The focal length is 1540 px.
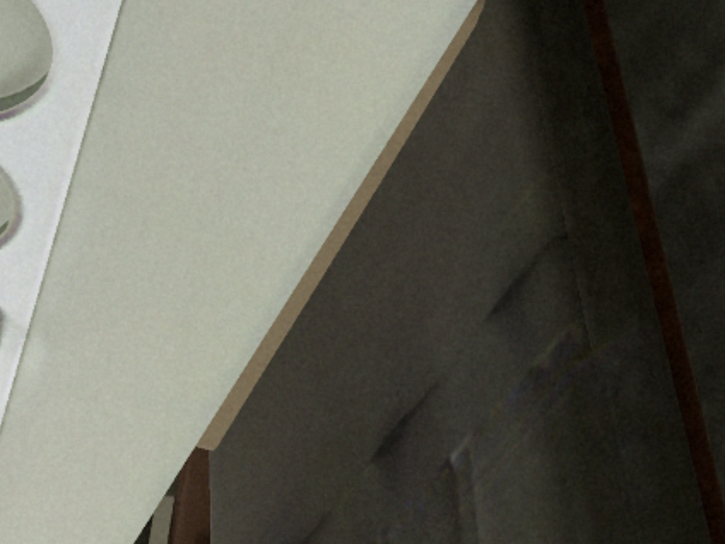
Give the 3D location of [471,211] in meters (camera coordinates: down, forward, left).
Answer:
(-0.025, 0.643, -0.045)

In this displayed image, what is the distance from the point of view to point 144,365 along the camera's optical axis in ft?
1.16

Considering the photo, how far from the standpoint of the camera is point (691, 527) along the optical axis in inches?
20.30

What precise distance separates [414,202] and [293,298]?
156 mm

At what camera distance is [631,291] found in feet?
1.84

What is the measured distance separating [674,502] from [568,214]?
0.12 metres

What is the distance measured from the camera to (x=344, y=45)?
0.26 meters

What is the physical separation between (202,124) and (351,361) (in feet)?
1.60

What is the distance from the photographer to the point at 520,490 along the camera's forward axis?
0.58m

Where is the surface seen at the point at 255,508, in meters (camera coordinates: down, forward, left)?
(0.133, 0.886, 0.060)

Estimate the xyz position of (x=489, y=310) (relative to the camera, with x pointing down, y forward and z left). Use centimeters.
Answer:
(1.5, 61.7, -5.1)

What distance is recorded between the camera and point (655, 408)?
1.756 ft

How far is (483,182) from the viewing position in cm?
63.4

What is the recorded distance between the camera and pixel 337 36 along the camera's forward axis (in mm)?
260

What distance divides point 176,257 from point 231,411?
2.089 feet

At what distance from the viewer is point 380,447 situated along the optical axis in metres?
0.71

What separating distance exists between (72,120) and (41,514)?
0.17m
